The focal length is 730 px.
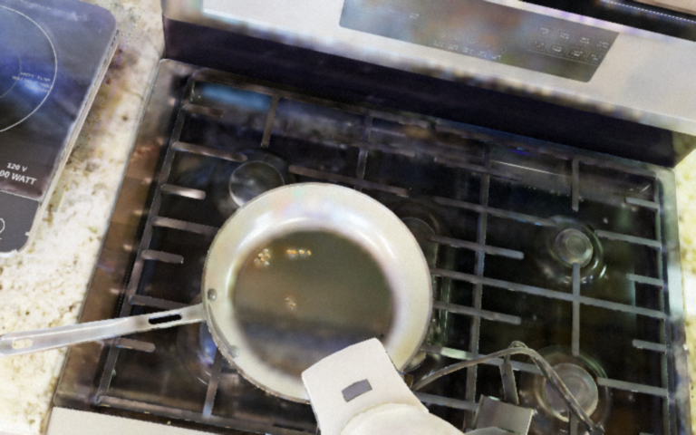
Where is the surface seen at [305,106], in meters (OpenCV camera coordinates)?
(-0.059, -0.156, 1.030)

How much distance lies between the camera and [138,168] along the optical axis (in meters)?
0.94

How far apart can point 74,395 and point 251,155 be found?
37.9 centimetres

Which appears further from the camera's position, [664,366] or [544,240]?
[544,240]

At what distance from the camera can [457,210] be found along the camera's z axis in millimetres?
1027

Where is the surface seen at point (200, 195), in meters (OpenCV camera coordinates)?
(-0.185, -0.028, 0.922)

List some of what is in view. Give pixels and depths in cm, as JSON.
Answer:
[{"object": "steel frying pan", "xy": [267, 294], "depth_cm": 87.8}, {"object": "stove grate", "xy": [160, 190], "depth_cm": 92.2}, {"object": "burner cap", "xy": [574, 248], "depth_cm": 101.0}]

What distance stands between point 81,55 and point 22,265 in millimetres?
273

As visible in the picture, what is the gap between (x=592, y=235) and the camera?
3.410 ft

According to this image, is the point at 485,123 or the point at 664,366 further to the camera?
the point at 485,123

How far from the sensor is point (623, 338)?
98.8 cm

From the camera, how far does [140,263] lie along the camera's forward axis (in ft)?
2.90

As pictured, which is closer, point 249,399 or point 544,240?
point 249,399

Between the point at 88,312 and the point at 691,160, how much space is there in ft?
2.89

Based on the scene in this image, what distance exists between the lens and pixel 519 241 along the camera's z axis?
102.4cm

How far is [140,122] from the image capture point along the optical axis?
3.234 ft

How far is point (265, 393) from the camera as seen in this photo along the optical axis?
2.882 feet

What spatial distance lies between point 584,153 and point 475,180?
16.7 centimetres
